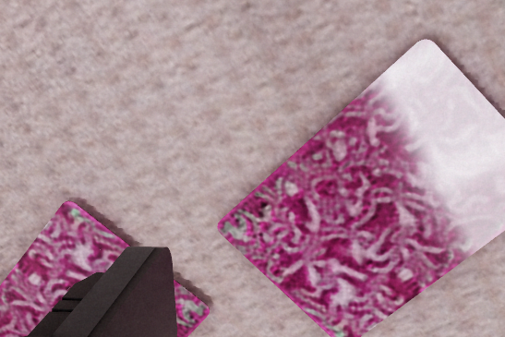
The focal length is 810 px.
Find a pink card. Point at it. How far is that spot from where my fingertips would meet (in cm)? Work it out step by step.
Where the fingertips would meet: at (406, 286), depth: about 15.2 cm
Pink card: at (414, 126), depth: about 22.2 cm
Forward = object depth - fingertip depth = 22.2 - 15.2 = 7.0 cm
Right of the fingertips: about 0.6 cm
Down from the fingertips: about -3.5 cm
Distance = sqrt(forward^2 + right^2 + down^2) = sqrt(7.0^2 + 0.6^2 + (-3.5)^2) = 7.8 cm
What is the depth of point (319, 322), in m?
0.253
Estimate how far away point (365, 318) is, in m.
0.250
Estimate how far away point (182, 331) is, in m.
0.263
